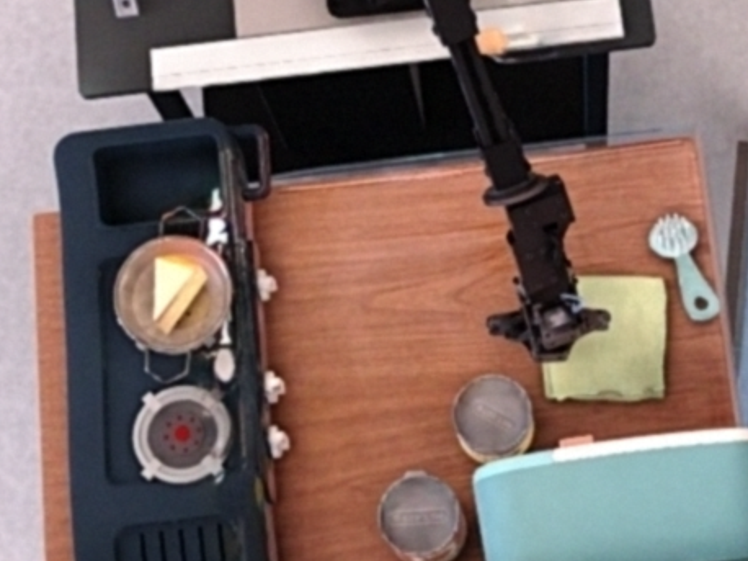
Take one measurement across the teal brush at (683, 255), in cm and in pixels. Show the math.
Physical span ≈ 9.5 cm
Edge pixels: (664, 220), (715, 313)
Span in the image = √((715 - 664)² + (313 - 220)²) = 106 px
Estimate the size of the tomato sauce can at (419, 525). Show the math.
Physical span ≈ 6.6 cm
Edge pixels: (394, 551), (453, 492)
Span in the image = √((453 - 394)² + (551 - 492)²) = 83 px
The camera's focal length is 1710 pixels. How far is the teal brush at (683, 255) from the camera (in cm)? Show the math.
Depth = focal length × physical span / span in the image = 1710 × 9.5 / 106 = 153.3 cm
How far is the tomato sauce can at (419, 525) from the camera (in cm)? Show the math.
Depth = focal length × physical span / span in the image = 1710 × 6.6 / 83 = 136.0 cm
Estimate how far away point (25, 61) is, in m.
2.311
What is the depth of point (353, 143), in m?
2.076
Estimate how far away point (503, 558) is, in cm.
128.7
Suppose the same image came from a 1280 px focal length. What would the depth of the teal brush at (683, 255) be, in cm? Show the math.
Depth = focal length × physical span / span in the image = 1280 × 9.5 / 106 = 114.7 cm
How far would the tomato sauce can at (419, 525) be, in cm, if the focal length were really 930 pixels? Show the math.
Depth = focal length × physical span / span in the image = 930 × 6.6 / 83 = 74.0 cm
